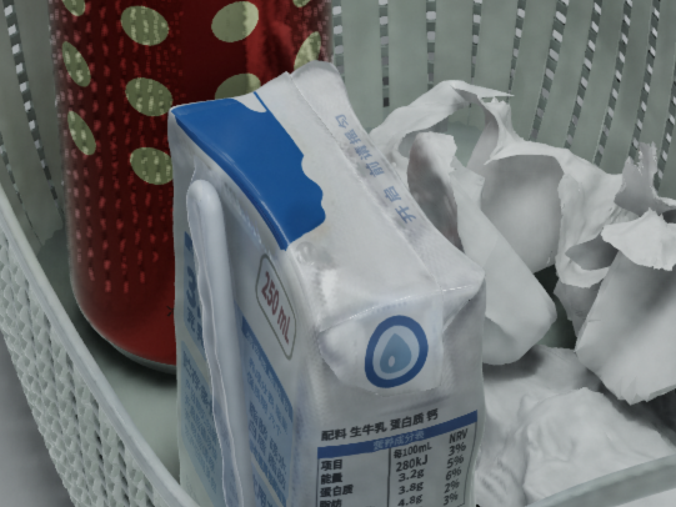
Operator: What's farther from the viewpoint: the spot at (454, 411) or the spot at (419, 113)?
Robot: The spot at (419, 113).
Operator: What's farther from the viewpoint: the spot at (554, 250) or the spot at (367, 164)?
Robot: The spot at (554, 250).
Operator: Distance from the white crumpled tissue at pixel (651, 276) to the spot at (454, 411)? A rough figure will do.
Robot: About 8 centimetres.
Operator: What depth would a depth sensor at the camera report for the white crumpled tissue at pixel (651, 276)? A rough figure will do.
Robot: About 78 centimetres.
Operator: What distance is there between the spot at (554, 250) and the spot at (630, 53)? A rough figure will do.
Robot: About 4 centimetres.
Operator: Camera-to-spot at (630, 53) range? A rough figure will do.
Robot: About 82 centimetres.
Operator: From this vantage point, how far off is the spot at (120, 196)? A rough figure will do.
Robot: About 78 centimetres.
